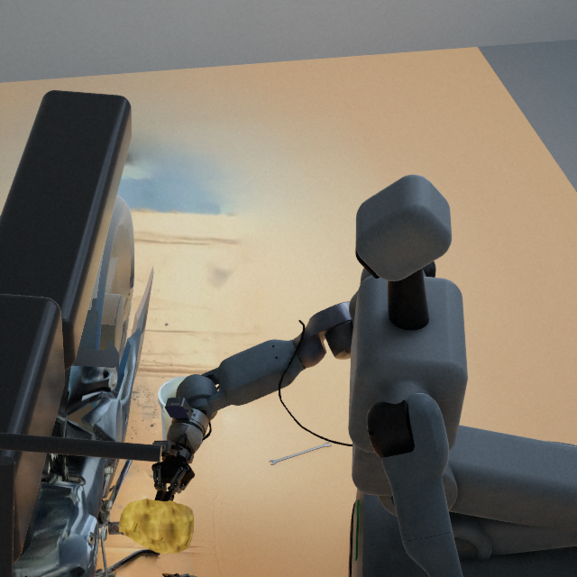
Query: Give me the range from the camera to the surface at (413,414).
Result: About 2.3 m.
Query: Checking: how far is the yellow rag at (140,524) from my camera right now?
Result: Estimated at 2.7 m.
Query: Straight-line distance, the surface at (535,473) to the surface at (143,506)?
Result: Best guess: 0.8 m.
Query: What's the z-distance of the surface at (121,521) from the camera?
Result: Roughly 2.7 m.
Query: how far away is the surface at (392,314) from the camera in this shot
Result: Around 2.5 m.
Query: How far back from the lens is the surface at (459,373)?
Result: 2.4 m.
